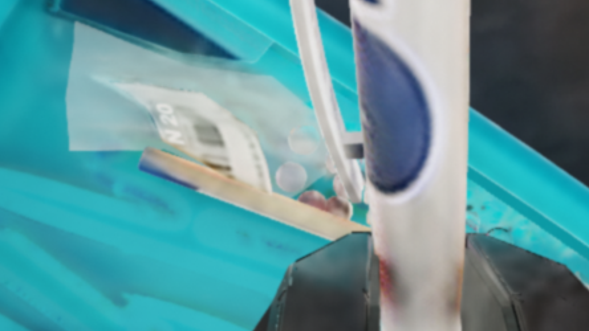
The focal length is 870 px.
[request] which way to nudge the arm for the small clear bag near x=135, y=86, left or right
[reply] left
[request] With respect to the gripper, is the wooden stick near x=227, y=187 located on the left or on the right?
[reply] left
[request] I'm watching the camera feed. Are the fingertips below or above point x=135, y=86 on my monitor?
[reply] below
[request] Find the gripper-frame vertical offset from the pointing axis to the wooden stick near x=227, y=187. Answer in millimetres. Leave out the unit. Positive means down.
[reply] 35
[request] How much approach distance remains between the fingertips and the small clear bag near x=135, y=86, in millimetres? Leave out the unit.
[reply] 64
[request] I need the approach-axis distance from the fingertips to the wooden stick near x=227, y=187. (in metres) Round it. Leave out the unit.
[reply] 0.07
